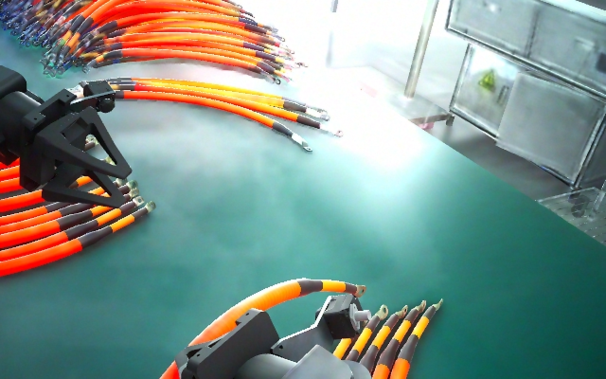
**Question:** Can you tell how far the orange cable at (304, 109) is from the camera? (Unit: centimetres) Format: JSON
**Answer:** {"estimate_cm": 147.3}

**Question:** Depth reading at the spot at (199, 20)? (Unit: centimetres) Format: JSON
**Answer:** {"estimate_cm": 170.6}

**Question:** Tell me the distance from the camera to the spot at (226, 103). (Unit: centimetres) Format: JSON
**Answer:** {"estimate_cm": 141.4}

**Question:** Depth ordering question: the spot at (84, 239) in front of the spot at (101, 108) relative to the camera? Format: JSON
**Answer:** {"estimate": false}

**Question:** Work out how far the spot at (400, 365) is from the camera's viewpoint. (Unit: centimetres) Format: JSON
**Answer:** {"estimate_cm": 79.7}

**Question:** is the spot at (70, 62) closer than 71 cm to the camera
Format: JSON
**Answer:** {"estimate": false}

**Question:** Please compute the straight-line distance between the spot at (70, 62) and the orange cable at (304, 109). (Unit: centimetres) Format: JSON
**Answer:** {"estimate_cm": 55.8}

